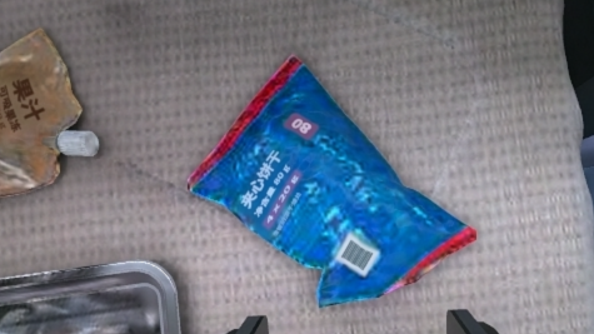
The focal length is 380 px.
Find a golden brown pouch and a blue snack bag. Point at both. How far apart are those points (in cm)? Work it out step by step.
Golden brown pouch: at (19, 85), depth ≈ 28.9 cm
Blue snack bag: at (337, 215), depth ≈ 26.2 cm
Offset across the image ≈ 26.4 cm
Depth offset = 28.9 - 26.2 = 2.7 cm
Total distance = √(offset across the image² + depth offset²) = √(26.4² + 2.7²) = 26.5 cm
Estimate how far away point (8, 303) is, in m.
0.295
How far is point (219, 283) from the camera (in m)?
0.290
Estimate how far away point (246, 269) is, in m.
0.290
